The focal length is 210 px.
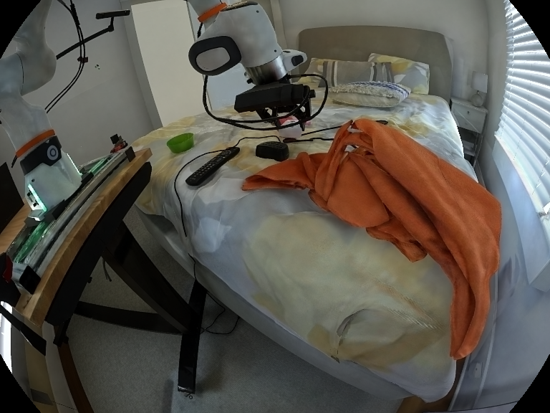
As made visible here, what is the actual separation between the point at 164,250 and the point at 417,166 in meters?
1.429

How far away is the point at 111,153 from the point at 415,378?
0.965m

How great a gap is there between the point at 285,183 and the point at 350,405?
855mm

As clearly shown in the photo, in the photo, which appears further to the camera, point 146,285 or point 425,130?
point 425,130

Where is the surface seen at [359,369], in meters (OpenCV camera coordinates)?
(0.190, 0.365, 0.358)

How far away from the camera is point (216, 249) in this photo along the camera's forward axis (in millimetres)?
486

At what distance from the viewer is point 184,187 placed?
1.853 feet

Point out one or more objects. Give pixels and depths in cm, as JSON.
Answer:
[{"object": "bedside lamp", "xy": [482, 80], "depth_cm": 97.5}, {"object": "black remote control", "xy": [200, 176], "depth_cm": 56.0}, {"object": "green bowl", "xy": [175, 143], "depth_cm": 82.6}, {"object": "orange towel", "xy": [395, 187], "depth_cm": 28.3}]

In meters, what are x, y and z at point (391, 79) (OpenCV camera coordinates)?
(0.975, -1.059, 1.399)

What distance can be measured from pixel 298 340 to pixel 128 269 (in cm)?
48.2

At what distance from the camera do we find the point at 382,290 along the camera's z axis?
33.3 centimetres

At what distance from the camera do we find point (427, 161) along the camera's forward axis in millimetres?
274

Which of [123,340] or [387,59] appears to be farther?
[387,59]

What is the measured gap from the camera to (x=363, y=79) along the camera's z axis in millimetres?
1399

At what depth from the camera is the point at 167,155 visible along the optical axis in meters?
0.808

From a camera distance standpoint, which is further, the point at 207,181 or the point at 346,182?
the point at 207,181

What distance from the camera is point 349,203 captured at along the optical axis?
340mm

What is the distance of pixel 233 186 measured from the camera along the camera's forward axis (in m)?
0.503
